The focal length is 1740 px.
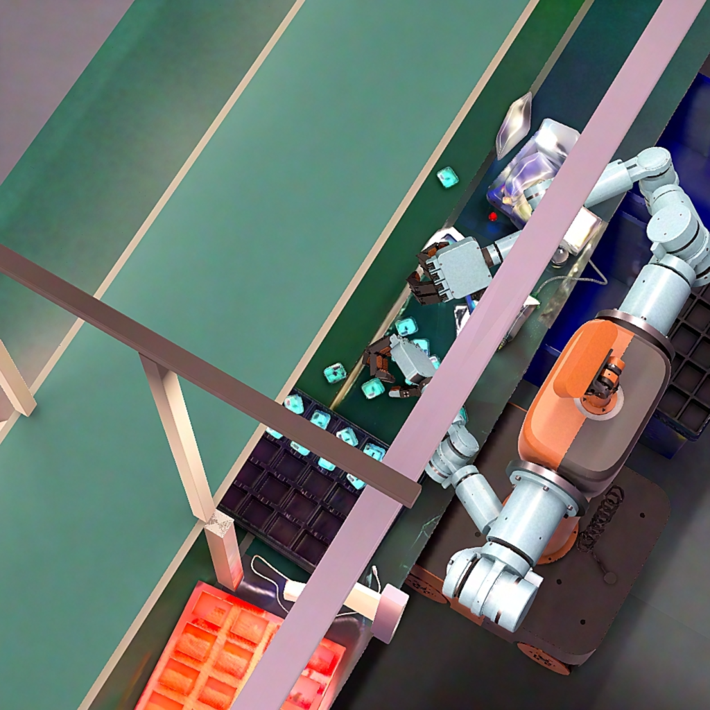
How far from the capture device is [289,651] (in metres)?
2.180

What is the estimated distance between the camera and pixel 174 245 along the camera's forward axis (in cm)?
334.1

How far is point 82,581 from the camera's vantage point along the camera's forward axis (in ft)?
10.268

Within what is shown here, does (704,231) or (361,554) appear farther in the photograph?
(704,231)

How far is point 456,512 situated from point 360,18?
1.240 m

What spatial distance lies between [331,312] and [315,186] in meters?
0.261

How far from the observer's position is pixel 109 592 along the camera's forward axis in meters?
3.124

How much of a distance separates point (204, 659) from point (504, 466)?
980 mm

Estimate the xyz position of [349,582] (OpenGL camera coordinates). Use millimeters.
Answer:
(-7, -288, -2208)

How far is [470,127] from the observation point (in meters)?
3.933

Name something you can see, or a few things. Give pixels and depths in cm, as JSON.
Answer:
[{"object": "shiny bag", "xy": [514, 134], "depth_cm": 390.9}]

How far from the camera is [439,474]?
11.534ft

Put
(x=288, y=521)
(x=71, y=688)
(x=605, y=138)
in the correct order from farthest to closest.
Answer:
(x=288, y=521), (x=71, y=688), (x=605, y=138)

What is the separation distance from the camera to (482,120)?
393.9 cm

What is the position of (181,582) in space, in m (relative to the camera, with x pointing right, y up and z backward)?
(-0.359, -0.470, -3.593)

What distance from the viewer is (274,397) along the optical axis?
3244 mm

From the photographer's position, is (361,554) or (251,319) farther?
(251,319)

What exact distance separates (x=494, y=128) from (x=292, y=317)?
0.888 metres
